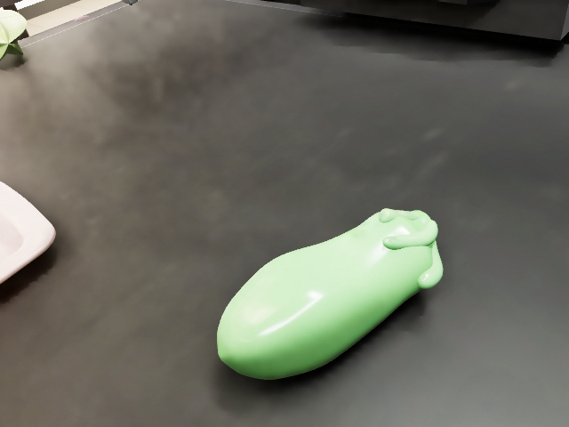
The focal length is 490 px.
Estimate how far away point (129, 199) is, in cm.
23.3
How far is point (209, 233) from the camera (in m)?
0.206
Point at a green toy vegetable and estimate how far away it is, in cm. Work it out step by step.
Position in the image: (344, 276)
Endpoints: (217, 352), (436, 243)
Span in pixels = √((436 - 217)² + (352 - 243)²) = 245 px
Actual span ≈ 7.3 cm
Depth = focal length × actual span / span in pixels = 490 × 7.3 / 245 = 14.6 cm
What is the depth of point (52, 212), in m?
0.233
